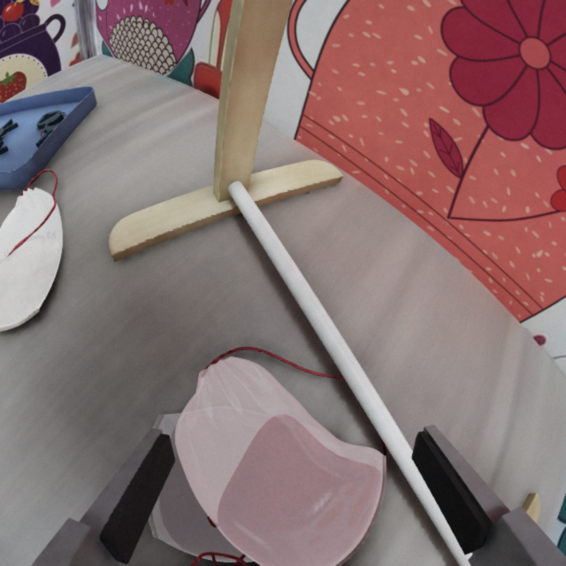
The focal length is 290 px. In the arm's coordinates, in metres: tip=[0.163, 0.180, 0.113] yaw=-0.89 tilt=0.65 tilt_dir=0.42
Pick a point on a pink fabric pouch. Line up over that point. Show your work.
Pink fabric pouch: pixel (266, 508)
Spot straight below the gripper: (268, 442)
Gap right in the picture ≈ -0.001 m
Gap up in the picture ≈ -0.038 m
Picture right, in the arm's axes = (cos(yaw), sin(yaw)) = (cos(-0.89), sin(-0.89)) = (0.629, -0.777)
Picture up, in the arm's axes = (-sin(yaw), cos(yaw)) = (0.777, 0.629)
Move = gap right × picture right + gap up × picture up = -0.001 × (0.629, -0.777) + (-0.038) × (0.777, 0.629) = (-0.030, -0.023) m
Target = tip + move = (0.163, 0.180) + (-0.030, -0.023) = (0.133, 0.157) m
Length of the move = √((-0.030)² + (-0.023)²) = 0.038 m
Lined up to begin with (within 0.02 m)? 0.038 ≥ 0.02, so no
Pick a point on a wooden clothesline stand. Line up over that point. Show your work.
Wooden clothesline stand: pixel (258, 25)
Spot straight below the gripper: (268, 442)
Gap right in the picture ≈ -0.028 m
Gap up in the picture ≈ 0.168 m
Picture right, in the arm's axes = (cos(yaw), sin(yaw)) = (cos(-0.89), sin(-0.89)) = (0.629, -0.777)
Picture up, in the arm's axes = (-sin(yaw), cos(yaw)) = (0.777, 0.629)
Move = gap right × picture right + gap up × picture up = -0.028 × (0.629, -0.777) + 0.168 × (0.777, 0.629) = (0.113, 0.127) m
Target = tip + move = (0.163, 0.180) + (0.113, 0.127) = (0.276, 0.307) m
Length of the move = √(0.113² + 0.127²) = 0.170 m
Lined up to begin with (within 0.02 m)? 0.170 ≥ 0.02, so no
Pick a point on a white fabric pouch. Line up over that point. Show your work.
White fabric pouch: pixel (20, 236)
Spot straight below the gripper: (268, 442)
Gap right in the picture ≈ -0.219 m
Gap up in the picture ≈ 0.126 m
Picture right, in the arm's axes = (cos(yaw), sin(yaw)) = (cos(-0.89), sin(-0.89)) = (0.629, -0.777)
Picture up, in the arm's axes = (-sin(yaw), cos(yaw)) = (0.777, 0.629)
Move = gap right × picture right + gap up × picture up = -0.219 × (0.629, -0.777) + 0.126 × (0.777, 0.629) = (-0.040, 0.249) m
Target = tip + move = (0.163, 0.180) + (-0.040, 0.249) = (0.123, 0.429) m
Length of the move = √((-0.040)² + 0.249²) = 0.252 m
Lined up to begin with (within 0.02 m)? 0.252 ≥ 0.02, so no
